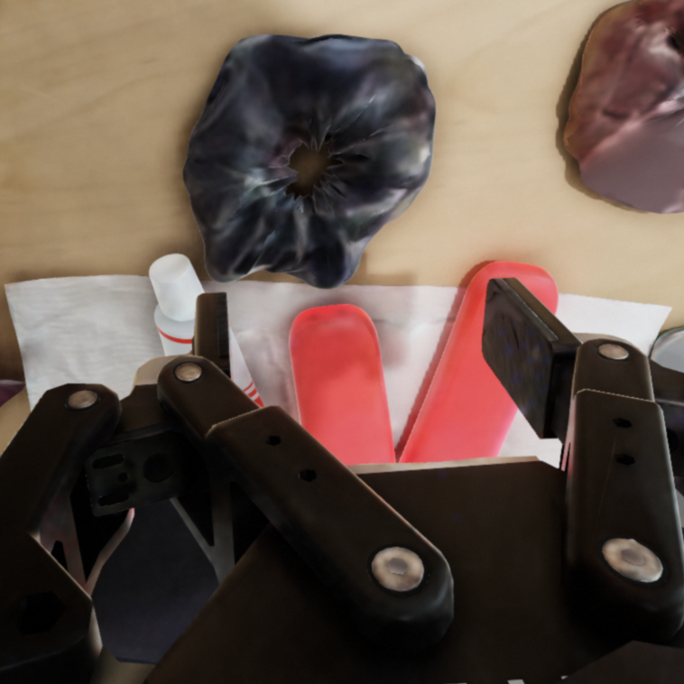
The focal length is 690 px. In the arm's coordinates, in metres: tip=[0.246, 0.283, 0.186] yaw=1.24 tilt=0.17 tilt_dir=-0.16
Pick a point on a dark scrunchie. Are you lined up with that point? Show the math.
Dark scrunchie: at (371, 108)
Going straight down, the gripper lands at: (305, 165)
Gap right in the image ≈ 0.020 m
Gap up in the image ≈ 0.026 m
Image right, in the arm's axes = (cos(yaw), sin(yaw)) = (cos(1.24), sin(1.24)) = (0.325, 0.946)
Image up, in the arm's axes = (-sin(yaw), cos(yaw)) = (-0.946, 0.325)
Move = gap right × image right + gap up × image up = 0.020 × (0.325, 0.946) + 0.026 × (-0.946, 0.325) = (-0.018, 0.027) m
New position = tip + move = (0.246, 0.283) + (-0.018, 0.027) = (0.228, 0.310) m
Length of the move = √((-0.018)² + 0.027²) = 0.032 m
Lined up (within 0.02 m)? 0.032 ≥ 0.02, so no
